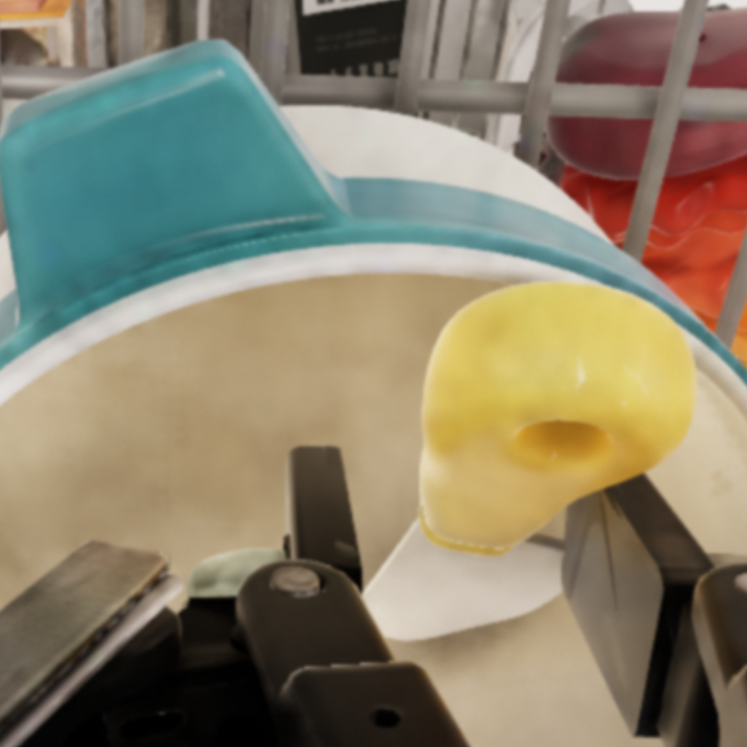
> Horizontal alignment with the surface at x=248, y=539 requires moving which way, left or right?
Left.
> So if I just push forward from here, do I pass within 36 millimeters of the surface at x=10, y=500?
No.
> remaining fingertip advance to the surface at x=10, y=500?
34 millimeters.
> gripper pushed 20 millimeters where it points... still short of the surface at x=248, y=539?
Yes.
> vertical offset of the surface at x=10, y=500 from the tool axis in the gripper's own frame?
14 millimeters down.
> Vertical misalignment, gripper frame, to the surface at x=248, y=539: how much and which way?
24 millimeters down.
